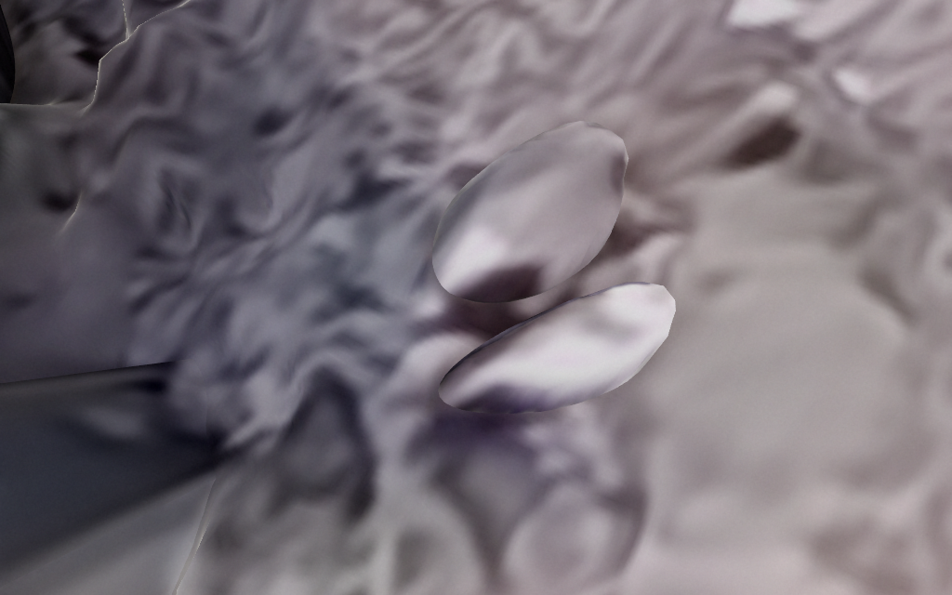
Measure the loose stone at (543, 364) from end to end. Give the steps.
Real size ≈ 5.5 cm
Endpoints: (450, 405), (675, 308)
Apparent size = √((675 - 450)² + (405 - 308)²) = 245 px
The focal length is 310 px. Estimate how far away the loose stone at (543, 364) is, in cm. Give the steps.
Depth = focal length × real size / apparent size = 310 × 5.5 / 245 = 7.0 cm
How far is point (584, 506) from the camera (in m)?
0.075
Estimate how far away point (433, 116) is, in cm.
10.0
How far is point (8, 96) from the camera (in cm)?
14.7
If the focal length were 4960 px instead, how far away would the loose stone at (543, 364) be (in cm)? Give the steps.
Depth = focal length × real size / apparent size = 4960 × 5.5 / 245 = 111.3 cm
